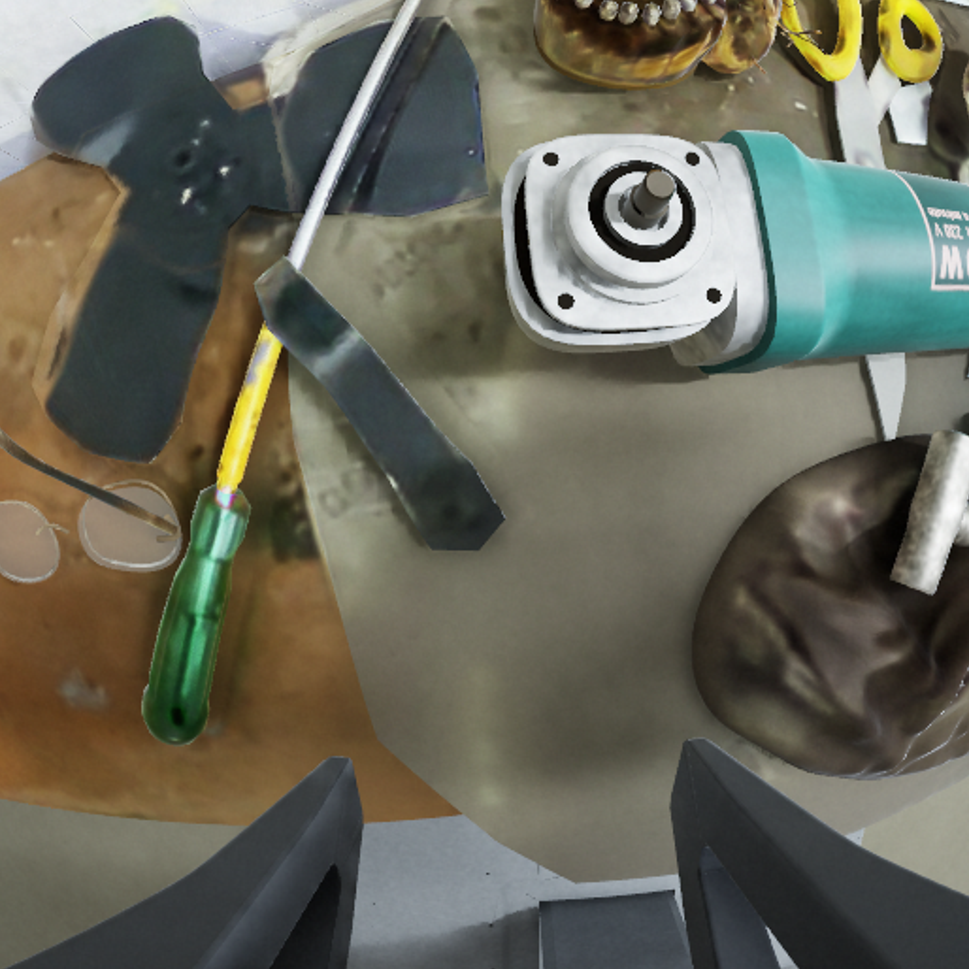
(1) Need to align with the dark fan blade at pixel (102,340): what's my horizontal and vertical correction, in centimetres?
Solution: left 17.4 cm; up 4.3 cm
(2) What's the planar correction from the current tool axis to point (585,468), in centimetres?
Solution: right 2.9 cm; down 1.0 cm
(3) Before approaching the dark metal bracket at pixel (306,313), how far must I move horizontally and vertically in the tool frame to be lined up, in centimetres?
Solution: left 7.3 cm; up 4.9 cm
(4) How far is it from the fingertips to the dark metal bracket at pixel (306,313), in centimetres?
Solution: 18.1 cm
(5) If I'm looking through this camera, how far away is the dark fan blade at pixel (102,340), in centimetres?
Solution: 23.0 cm
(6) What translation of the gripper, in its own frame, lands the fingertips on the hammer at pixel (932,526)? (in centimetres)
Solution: right 15.9 cm; down 2.0 cm; forward 11.8 cm
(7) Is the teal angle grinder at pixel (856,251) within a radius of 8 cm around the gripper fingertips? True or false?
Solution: false
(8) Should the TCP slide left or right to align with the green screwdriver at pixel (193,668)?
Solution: left
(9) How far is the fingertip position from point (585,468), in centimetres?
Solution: 16.6 cm
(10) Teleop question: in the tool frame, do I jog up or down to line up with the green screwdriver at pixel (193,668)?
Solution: down
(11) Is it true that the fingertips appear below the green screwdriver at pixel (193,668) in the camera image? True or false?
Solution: true
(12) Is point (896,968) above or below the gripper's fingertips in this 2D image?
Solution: below
